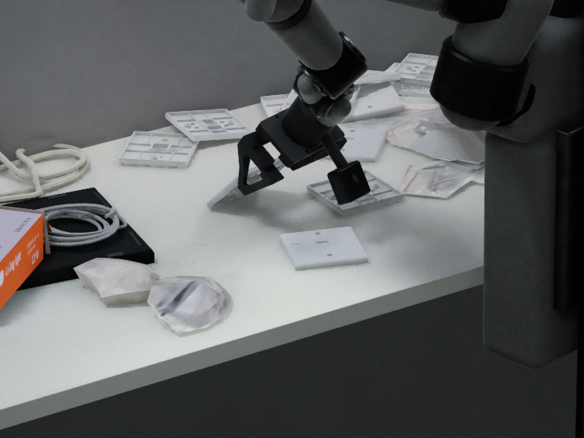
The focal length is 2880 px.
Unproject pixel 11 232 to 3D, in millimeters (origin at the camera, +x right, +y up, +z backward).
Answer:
(-326, -15, -3354)

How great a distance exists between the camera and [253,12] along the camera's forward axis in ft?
10.176

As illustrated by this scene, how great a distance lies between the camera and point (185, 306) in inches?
129.06

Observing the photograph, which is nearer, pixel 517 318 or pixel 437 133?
pixel 517 318

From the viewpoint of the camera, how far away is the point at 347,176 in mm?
3428

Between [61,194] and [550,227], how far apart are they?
2.232 feet

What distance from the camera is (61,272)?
337.9 centimetres

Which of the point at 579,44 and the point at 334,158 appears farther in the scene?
the point at 334,158

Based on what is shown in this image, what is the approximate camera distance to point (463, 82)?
9.994ft

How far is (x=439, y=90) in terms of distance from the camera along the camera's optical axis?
3.070 metres

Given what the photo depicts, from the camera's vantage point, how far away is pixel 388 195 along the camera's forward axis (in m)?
3.579

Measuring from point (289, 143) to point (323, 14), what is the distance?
260 mm

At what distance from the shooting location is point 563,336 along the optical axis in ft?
10.753

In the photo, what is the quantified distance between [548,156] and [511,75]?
0.150m

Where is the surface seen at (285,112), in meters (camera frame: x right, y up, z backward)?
(-0.008, 0.129, -3.467)

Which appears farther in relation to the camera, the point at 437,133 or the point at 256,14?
the point at 437,133

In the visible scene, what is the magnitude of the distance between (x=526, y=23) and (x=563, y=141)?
0.182 meters
